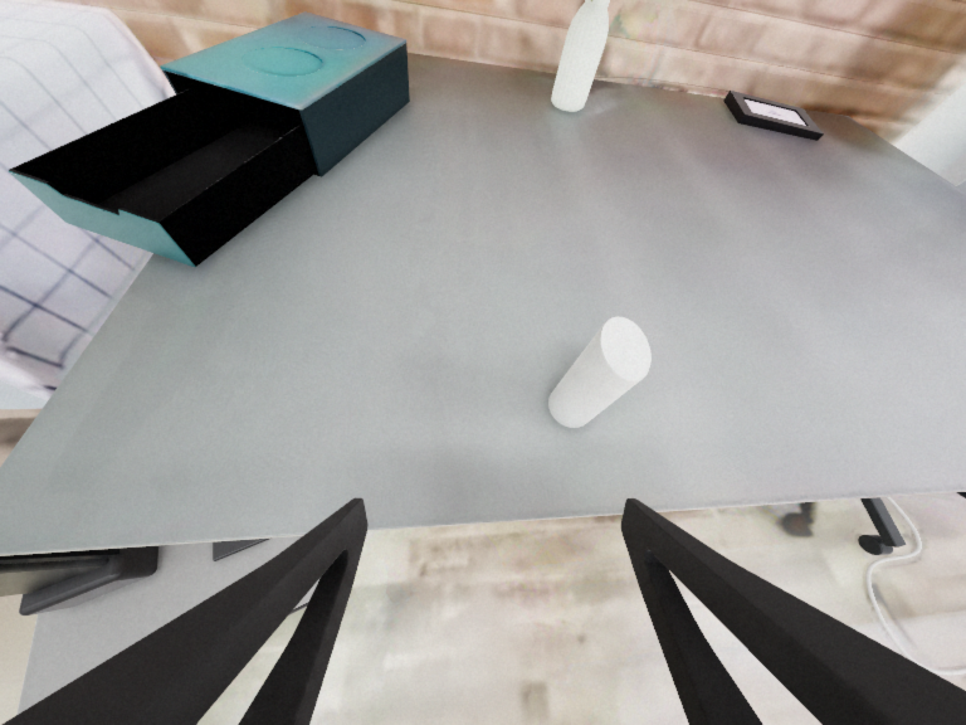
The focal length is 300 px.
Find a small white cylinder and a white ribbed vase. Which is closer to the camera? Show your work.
Small white cylinder: at (613, 365), depth ≈ 15.2 cm
White ribbed vase: at (593, 18), depth ≈ 43.1 cm
Comparison: 15.2 < 43.1
Closer: small white cylinder
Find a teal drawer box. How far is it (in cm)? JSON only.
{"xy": [271, 129], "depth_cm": 37.5}
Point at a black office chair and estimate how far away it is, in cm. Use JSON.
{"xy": [883, 524], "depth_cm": 89.6}
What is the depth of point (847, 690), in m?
0.042
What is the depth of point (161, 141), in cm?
30.3
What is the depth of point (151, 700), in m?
0.039
